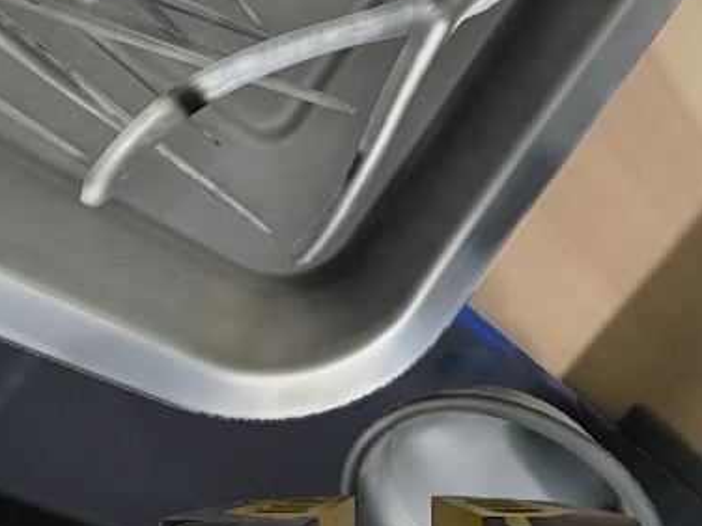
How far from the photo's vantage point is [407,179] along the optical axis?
11.3 cm

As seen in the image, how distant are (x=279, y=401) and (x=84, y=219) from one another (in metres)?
0.06

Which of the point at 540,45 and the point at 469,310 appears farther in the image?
the point at 469,310

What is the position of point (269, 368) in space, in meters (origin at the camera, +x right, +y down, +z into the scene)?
(-0.016, 0.021, 0.095)

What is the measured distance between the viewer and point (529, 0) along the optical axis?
0.10 metres

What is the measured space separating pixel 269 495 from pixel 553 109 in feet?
0.43

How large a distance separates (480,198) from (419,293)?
0.081 ft

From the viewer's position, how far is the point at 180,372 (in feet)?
0.29

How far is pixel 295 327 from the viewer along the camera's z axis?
0.11m

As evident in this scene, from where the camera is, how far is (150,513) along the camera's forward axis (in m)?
0.13

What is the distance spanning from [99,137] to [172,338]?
4.7cm

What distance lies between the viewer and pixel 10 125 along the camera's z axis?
0.304 ft

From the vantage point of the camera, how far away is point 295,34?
8.7cm

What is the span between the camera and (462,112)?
10.8 cm

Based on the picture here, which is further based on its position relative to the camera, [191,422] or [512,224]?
[191,422]

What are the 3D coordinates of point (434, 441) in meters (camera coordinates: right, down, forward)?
(0.026, 0.052, 0.135)
